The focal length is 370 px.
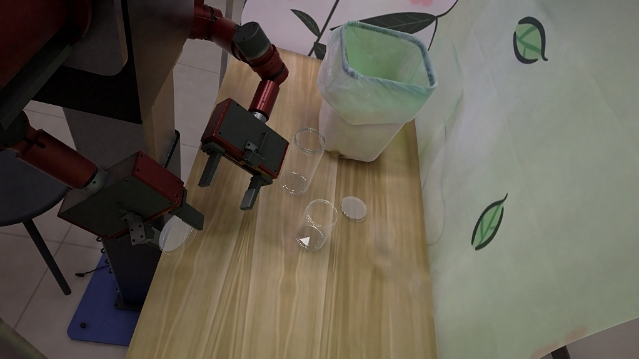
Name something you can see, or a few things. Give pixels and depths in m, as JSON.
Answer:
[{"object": "jar lid", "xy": [351, 212], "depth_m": 0.881}, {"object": "trash bin", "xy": [358, 91], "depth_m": 0.783}, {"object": "empty clear jar", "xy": [315, 225], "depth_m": 0.725}]

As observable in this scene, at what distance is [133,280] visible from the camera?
44.34 inches

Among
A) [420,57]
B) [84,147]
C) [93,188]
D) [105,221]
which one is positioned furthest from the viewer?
[420,57]

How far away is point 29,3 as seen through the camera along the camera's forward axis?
1.000 feet

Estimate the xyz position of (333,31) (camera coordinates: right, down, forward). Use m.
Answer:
(0.034, -0.357, 0.893)

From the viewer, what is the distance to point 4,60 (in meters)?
0.29

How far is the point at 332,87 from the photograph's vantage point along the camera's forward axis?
0.80 metres

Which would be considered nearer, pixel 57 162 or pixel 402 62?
pixel 57 162

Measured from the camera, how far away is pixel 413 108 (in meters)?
0.83

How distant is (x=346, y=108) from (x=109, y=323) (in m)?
1.08

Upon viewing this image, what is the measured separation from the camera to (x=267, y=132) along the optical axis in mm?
701

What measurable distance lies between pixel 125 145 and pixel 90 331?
877 mm

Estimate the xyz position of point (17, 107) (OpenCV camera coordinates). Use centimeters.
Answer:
(-26.5, -6.4, 32.6)

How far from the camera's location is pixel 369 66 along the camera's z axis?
98.0 centimetres

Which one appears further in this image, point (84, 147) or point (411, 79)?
point (411, 79)

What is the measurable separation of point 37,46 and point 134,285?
0.99 meters

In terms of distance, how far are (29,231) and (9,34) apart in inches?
38.52

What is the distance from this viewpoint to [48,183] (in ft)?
3.35
